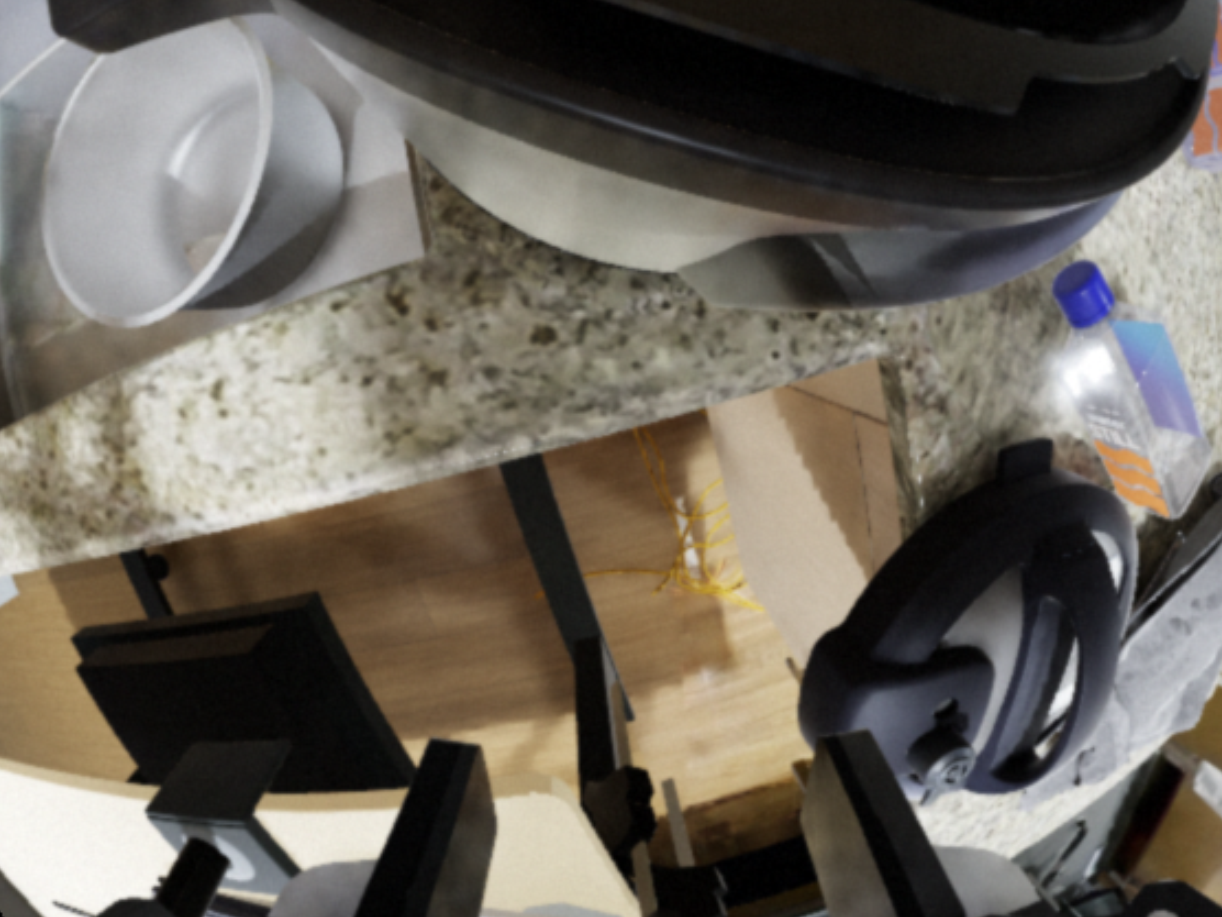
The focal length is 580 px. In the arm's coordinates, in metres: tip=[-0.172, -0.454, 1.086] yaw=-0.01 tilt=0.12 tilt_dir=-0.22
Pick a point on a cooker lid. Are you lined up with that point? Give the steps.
Cooker lid: at (1027, 561)
Going straight down, the gripper lands at: (577, 343)
Gap right in the picture: about 0.208 m
Gap up in the picture: about -0.050 m
Picture right, in the arm's axes = (cos(yaw), sin(yaw)) = (cos(-0.01), sin(-0.01)) = (1.000, -0.010)
Picture up, in the arm's axes = (-sin(yaw), cos(yaw)) = (0.010, 1.000)
Move = gap right * picture right + gap up * picture up = 0.208 * (1.000, -0.010) + (-0.050) * (0.010, 1.000) = (0.207, -0.052) m
New position = tip + move = (-0.172, -0.454) + (0.207, -0.052) = (0.035, -0.506) m
Length of the move = sqrt(0.207^2 + (-0.052)^2) = 0.213 m
Lined up (within 0.02 m)? 0.213 >= 0.02, so no
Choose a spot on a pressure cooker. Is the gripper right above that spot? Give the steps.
Pressure cooker: at (1025, 20)
Going straight down, the gripper lands at: (577, 343)
Gap right in the picture: about 0.109 m
Gap up in the picture: about 0.152 m
Picture right, in the arm's axes = (cos(yaw), sin(yaw)) = (cos(-0.01), sin(-0.01)) = (1.000, -0.010)
Picture up, in the arm's axes = (-sin(yaw), cos(yaw)) = (0.010, 1.000)
Move = gap right * picture right + gap up * picture up = 0.109 * (1.000, -0.010) + 0.152 * (0.010, 1.000) = (0.111, 0.151) m
New position = tip + move = (-0.172, -0.454) + (0.111, 0.151) = (-0.061, -0.303) m
Length of the move = sqrt(0.111^2 + 0.151^2) = 0.187 m
Lined up (within 0.02 m)? 0.187 >= 0.02, so no
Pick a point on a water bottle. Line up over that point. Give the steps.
Water bottle: at (1126, 412)
Going straight down, the gripper lands at: (577, 343)
Gap right in the picture: about 0.276 m
Gap up in the picture: about 0.022 m, after correcting for the viewing angle (in raw pixels, the point is below the landing spot)
Picture right, in the arm's axes = (cos(yaw), sin(yaw)) = (cos(-0.01), sin(-0.01)) = (1.000, -0.010)
Picture up, in the arm's axes = (-sin(yaw), cos(yaw)) = (0.010, 1.000)
Move = gap right * picture right + gap up * picture up = 0.276 * (1.000, -0.010) + 0.022 * (0.010, 1.000) = (0.276, 0.019) m
New position = tip + move = (-0.172, -0.454) + (0.276, 0.019) = (0.104, -0.435) m
Length of the move = sqrt(0.276^2 + 0.019^2) = 0.277 m
Already lined up (within 0.02 m)? 0.277 >= 0.02, so no
